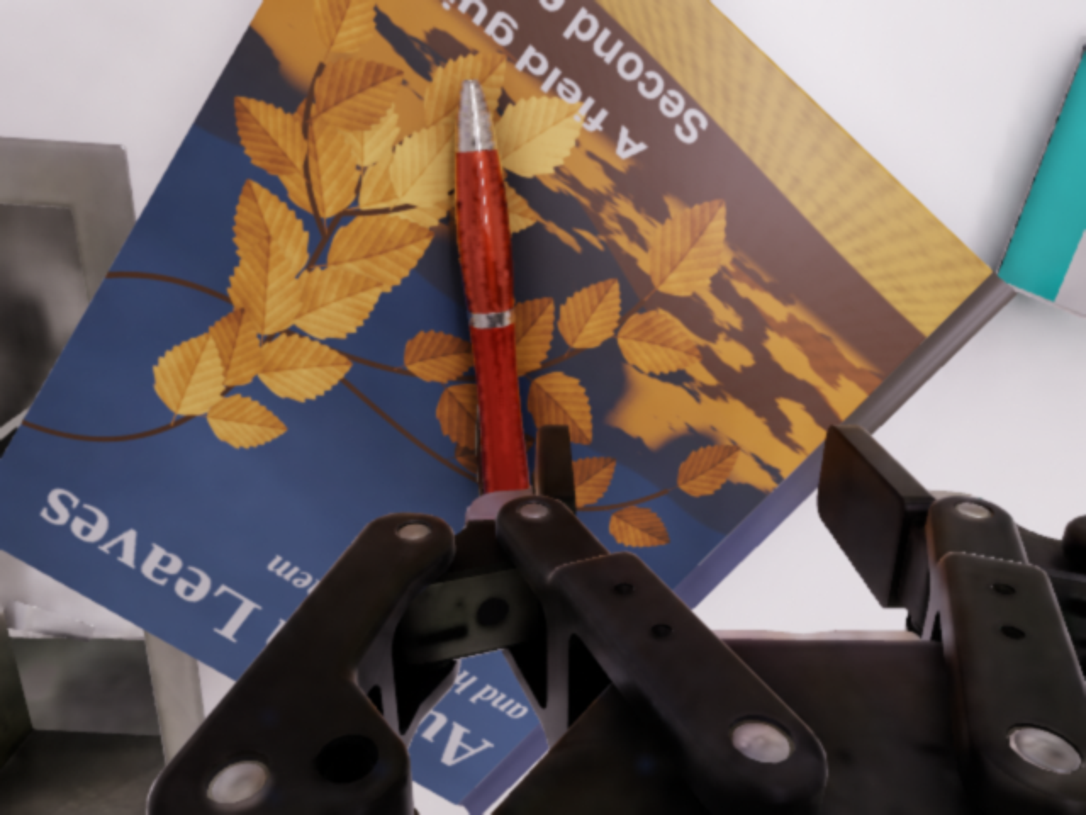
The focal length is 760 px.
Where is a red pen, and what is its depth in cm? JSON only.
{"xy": [474, 201], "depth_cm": 17.7}
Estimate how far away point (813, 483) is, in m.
0.219
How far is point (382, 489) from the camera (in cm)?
21.9
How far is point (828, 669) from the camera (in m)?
0.089
